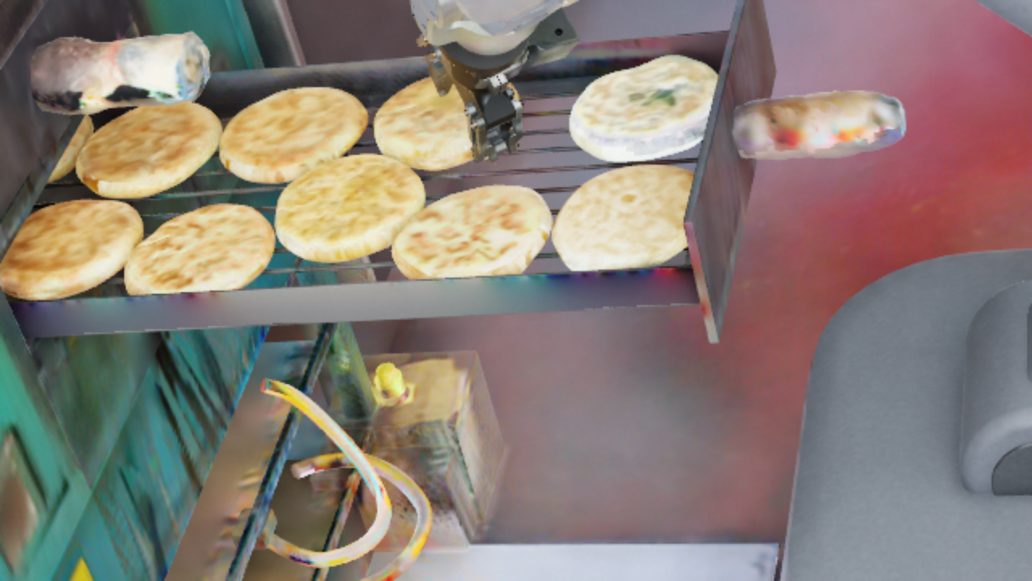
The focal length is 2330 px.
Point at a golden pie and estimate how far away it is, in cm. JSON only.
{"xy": [334, 208], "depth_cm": 178.7}
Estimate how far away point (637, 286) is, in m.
1.642
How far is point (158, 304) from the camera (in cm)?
174.3
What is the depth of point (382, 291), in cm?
169.2
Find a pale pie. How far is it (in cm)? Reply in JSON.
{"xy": [674, 94], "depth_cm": 180.2}
